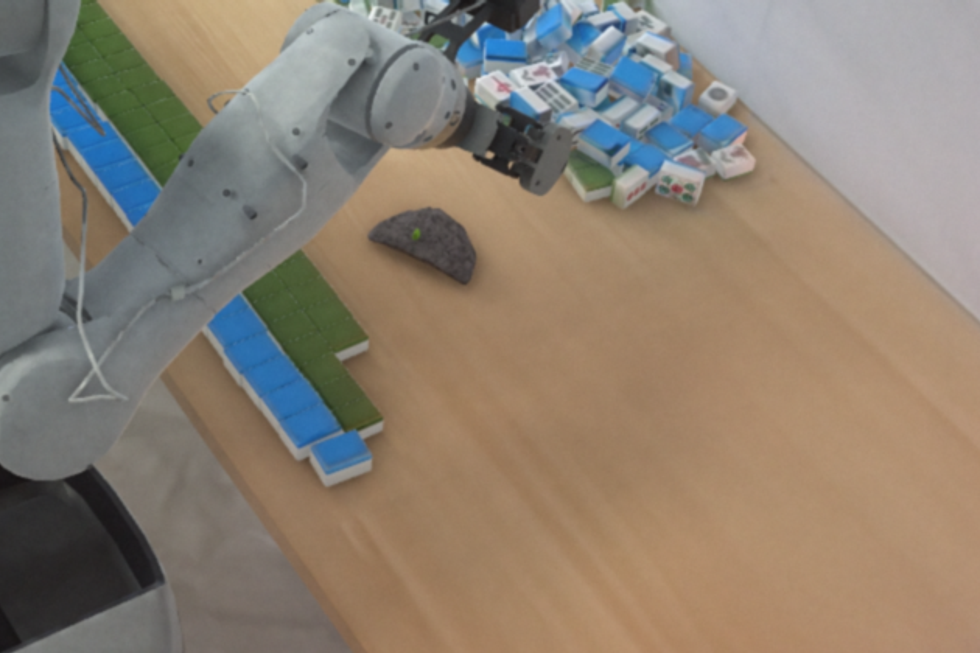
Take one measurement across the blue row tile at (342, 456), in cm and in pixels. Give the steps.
Actual size: about 4.7 cm
Edge pixels: (314, 467), (368, 447)
Apparent size = sqrt((368 - 314)^2 + (467 - 447)^2) = 58 px
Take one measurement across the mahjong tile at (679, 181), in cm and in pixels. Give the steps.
Actual size: about 4.5 cm
Edge pixels: (658, 174), (701, 188)
Apparent size = sqrt((701 - 658)^2 + (188 - 174)^2) = 45 px
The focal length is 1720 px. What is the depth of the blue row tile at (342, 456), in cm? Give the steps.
Distance from the camera = focal length * actual size / apparent size = 1720 * 4.7 / 58 = 139.4 cm
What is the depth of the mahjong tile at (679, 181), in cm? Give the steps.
Distance from the camera = focal length * actual size / apparent size = 1720 * 4.5 / 45 = 172.0 cm
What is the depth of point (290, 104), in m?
1.161
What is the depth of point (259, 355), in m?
1.489
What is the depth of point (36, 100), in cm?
105.6
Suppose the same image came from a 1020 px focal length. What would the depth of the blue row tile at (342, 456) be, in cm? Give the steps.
Distance from the camera = focal length * actual size / apparent size = 1020 * 4.7 / 58 = 82.7 cm
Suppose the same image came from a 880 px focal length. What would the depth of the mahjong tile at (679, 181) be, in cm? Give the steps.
Distance from the camera = focal length * actual size / apparent size = 880 * 4.5 / 45 = 88.0 cm
